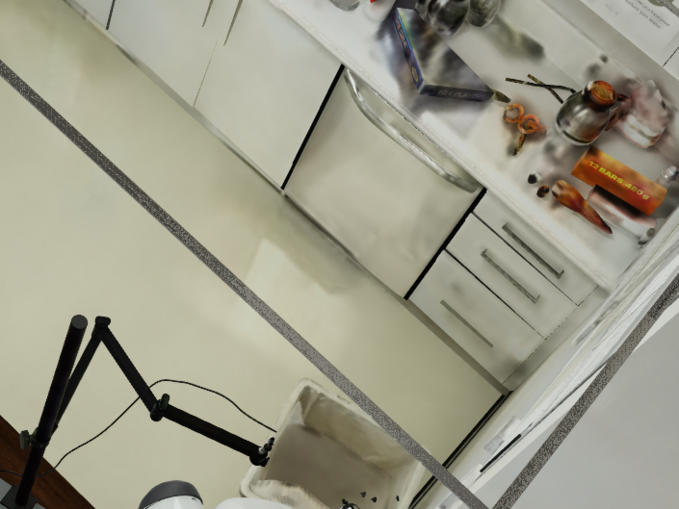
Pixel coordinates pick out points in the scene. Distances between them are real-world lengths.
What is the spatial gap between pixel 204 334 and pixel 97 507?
2.309ft

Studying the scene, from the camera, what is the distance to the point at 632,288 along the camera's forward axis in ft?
9.371

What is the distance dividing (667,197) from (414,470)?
4.264ft

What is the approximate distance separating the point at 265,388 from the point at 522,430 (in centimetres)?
166.7

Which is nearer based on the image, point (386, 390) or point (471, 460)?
point (471, 460)

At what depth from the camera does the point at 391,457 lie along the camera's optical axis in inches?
128.84

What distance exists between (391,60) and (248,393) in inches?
45.98

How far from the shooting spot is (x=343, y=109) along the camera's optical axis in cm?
385.6

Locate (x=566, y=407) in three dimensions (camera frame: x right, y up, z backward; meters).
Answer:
(0.387, -0.261, -2.045)

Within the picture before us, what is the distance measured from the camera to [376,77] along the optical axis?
3693mm

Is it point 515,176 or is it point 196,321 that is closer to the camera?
point 515,176

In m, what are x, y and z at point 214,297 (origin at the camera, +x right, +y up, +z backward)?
(-0.425, -0.147, -4.057)

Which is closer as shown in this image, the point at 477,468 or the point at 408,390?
the point at 477,468

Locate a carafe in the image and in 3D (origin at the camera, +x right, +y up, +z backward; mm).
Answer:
(572,123), at (727, 409, -3749)

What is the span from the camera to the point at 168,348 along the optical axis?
12.780ft

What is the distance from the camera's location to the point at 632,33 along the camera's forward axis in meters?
3.401

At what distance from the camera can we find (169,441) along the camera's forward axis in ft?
12.215

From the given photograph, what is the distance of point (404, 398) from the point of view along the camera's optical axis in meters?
4.090
